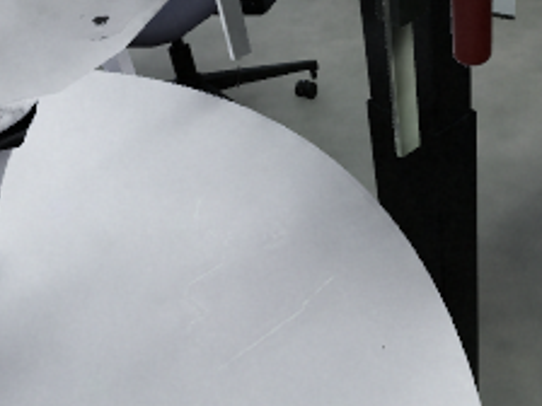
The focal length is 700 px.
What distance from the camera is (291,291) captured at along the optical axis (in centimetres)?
42.0

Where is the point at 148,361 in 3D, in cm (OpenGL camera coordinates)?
(-6.1, -8.4, -40.2)

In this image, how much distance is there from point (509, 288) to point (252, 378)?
1080 mm

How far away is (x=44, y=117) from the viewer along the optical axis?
24.96 inches

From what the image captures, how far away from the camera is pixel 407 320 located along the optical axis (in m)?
0.383

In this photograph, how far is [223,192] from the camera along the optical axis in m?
0.507

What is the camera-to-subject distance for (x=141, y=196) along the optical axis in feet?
1.708

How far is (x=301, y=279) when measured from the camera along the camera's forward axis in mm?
426

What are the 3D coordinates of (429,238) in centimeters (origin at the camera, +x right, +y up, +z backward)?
(14.4, -3.2, -62.0)

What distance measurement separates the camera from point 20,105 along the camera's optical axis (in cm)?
28.2

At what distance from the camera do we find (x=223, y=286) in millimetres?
434

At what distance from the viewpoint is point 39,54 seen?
0.225m

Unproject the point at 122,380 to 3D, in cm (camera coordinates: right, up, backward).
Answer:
(-7.3, -9.2, -39.6)

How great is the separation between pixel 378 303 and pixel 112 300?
0.516ft

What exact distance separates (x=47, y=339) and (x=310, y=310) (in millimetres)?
147
